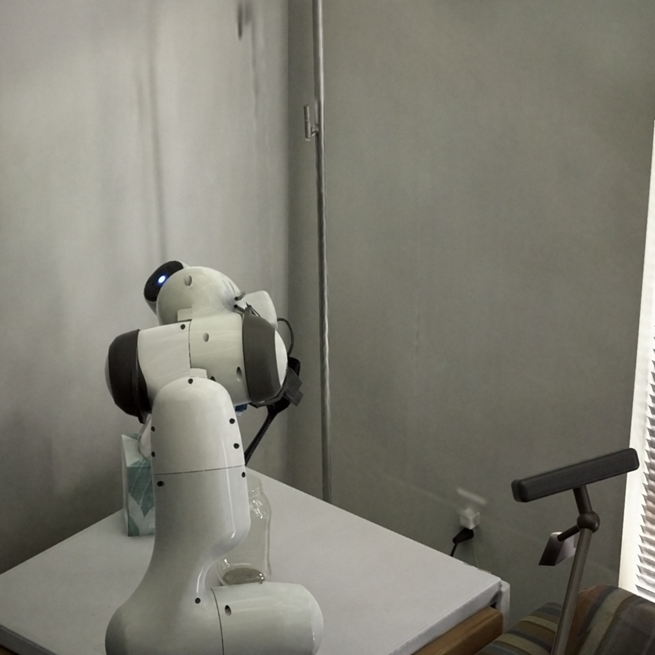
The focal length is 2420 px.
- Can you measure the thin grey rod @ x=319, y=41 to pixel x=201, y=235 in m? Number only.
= 0.58
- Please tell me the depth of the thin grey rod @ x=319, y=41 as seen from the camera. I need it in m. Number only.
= 3.78
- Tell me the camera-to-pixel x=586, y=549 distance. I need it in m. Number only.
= 3.05
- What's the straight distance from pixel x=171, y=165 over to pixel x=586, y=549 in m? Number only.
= 1.34
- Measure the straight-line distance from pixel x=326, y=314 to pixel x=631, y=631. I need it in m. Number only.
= 0.79
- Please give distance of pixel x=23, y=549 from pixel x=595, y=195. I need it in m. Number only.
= 1.14
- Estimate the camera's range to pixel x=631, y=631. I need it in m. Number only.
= 3.56
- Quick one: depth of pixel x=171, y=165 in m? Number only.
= 4.11
